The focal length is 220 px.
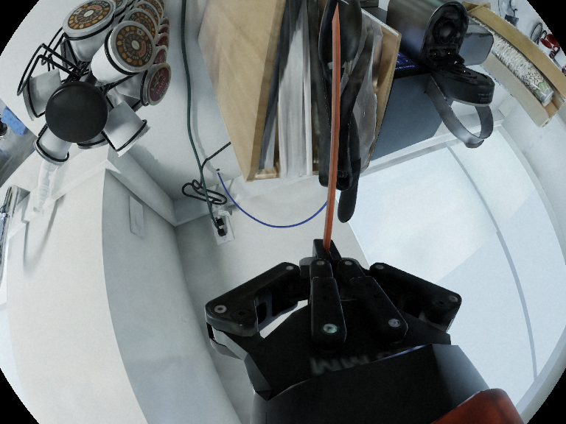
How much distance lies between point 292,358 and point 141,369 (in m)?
0.450

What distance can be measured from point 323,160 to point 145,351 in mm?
494

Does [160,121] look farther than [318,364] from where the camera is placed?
Yes

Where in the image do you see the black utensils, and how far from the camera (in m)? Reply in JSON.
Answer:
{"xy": [325, 127], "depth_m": 0.198}

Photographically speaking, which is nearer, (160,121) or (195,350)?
(160,121)

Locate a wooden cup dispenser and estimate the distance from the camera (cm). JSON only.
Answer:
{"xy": [486, 64], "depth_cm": 42.2}

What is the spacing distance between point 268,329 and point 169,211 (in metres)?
0.551

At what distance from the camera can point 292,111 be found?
0.190m

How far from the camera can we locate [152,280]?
50.7cm

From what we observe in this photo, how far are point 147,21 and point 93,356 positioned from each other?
0.550 m

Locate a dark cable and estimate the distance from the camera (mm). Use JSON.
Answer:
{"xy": [183, 50], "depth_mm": 344}

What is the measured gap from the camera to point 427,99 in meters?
0.302

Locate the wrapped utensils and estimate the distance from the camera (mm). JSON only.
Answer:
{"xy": [295, 123], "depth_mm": 195}

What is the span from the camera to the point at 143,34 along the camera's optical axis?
4.63 inches

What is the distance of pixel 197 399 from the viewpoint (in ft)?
1.337

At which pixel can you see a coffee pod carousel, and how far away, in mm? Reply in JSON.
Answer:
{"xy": [66, 117], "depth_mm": 112}

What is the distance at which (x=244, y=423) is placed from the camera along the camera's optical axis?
52.4 centimetres

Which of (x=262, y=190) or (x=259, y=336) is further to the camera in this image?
(x=262, y=190)

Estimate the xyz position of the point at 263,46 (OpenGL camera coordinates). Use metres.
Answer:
(-0.015, 0.129, -0.140)

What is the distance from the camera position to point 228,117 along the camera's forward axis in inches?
8.66

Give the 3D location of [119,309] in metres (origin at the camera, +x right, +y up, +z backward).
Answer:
(-0.324, -0.193, -0.327)

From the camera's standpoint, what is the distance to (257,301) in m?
0.097
